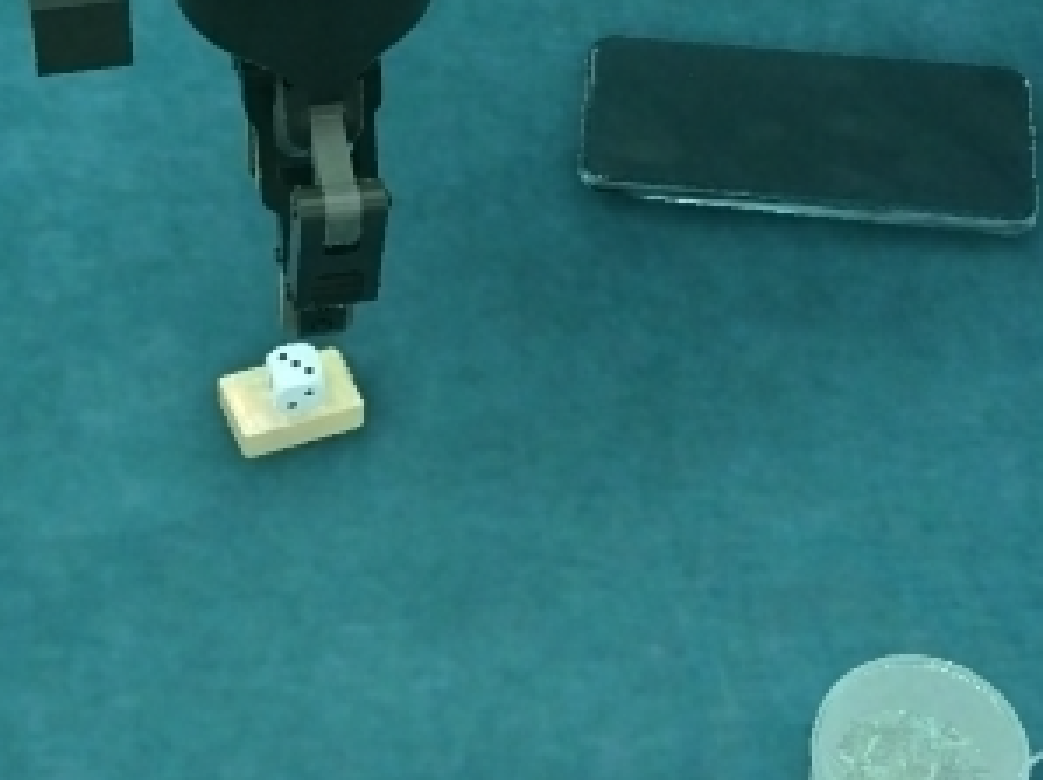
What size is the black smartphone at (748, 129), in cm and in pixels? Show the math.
Actual size ~ 16.3 cm
Endpoints: (584, 116), (1035, 153)
Size in pixels = sqrt((1035 - 584)**2 + (153 - 116)**2) = 453 px
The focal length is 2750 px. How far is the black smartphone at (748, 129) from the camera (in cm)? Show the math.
Depth = focal length * actual size / size in pixels = 2750 * 16.3 / 453 = 99.0 cm
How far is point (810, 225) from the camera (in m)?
0.983
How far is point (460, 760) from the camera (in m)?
0.851
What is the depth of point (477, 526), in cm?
90.3
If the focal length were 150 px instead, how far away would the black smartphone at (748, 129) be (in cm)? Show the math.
Depth = focal length * actual size / size in pixels = 150 * 16.3 / 453 = 5.4 cm
